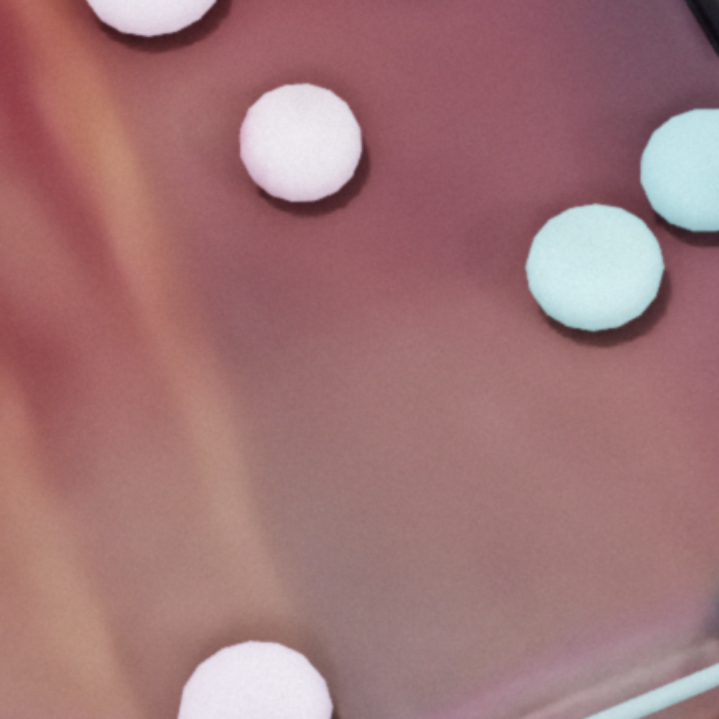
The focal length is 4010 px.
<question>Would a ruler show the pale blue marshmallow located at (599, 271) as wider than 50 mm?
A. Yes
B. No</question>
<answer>B. No</answer>
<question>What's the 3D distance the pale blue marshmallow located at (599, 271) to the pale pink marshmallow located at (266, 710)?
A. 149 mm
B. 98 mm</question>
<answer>B. 98 mm</answer>
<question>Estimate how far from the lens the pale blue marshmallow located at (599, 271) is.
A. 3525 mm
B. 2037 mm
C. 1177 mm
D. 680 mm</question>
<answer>D. 680 mm</answer>
